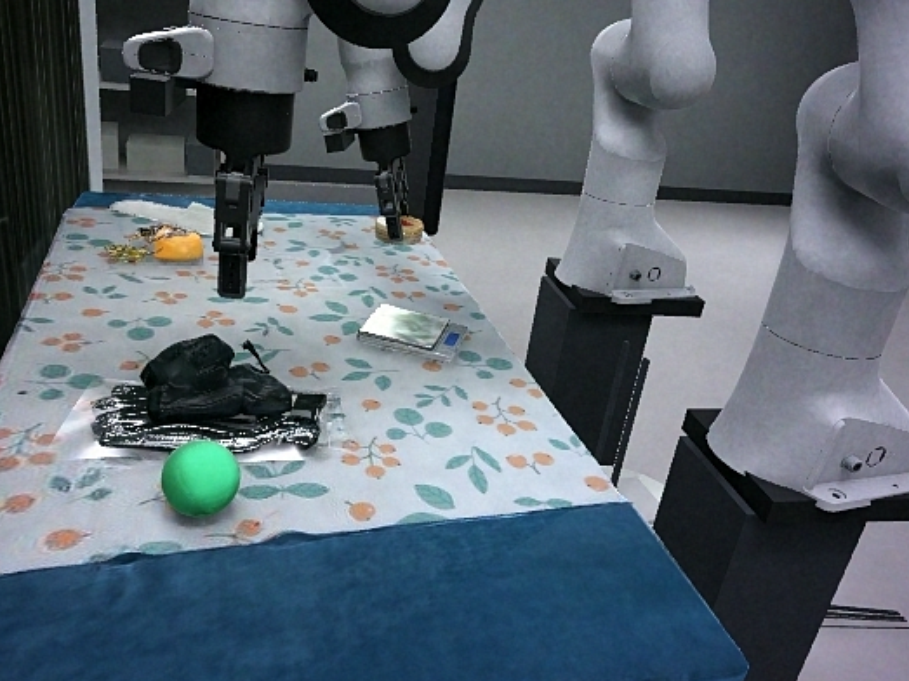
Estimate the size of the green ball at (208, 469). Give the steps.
Actual size: about 6.1 cm
Edge pixels: (172, 506), (228, 450)
Size in pixels = sqrt((228 - 172)^2 + (506 - 450)^2) = 79 px
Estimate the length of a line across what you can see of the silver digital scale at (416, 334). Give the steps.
Actual size: about 12.4 cm
Edge pixels: (366, 321), (460, 344)
Size in pixels = sqrt((460 - 366)^2 + (344 - 321)^2) = 97 px
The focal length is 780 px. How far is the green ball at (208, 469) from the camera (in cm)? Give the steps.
Depth = focal length * actual size / size in pixels = 780 * 6.1 / 79 = 60.2 cm
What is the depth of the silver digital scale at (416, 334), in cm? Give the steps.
Depth = focal length * actual size / size in pixels = 780 * 12.4 / 97 = 99.7 cm
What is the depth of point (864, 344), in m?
0.703
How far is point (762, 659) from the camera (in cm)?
85.0
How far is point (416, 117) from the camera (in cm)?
229.0
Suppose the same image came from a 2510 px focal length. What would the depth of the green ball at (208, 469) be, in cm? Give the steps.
Depth = focal length * actual size / size in pixels = 2510 * 6.1 / 79 = 193.8 cm
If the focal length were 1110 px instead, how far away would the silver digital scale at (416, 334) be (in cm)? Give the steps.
Depth = focal length * actual size / size in pixels = 1110 * 12.4 / 97 = 141.9 cm
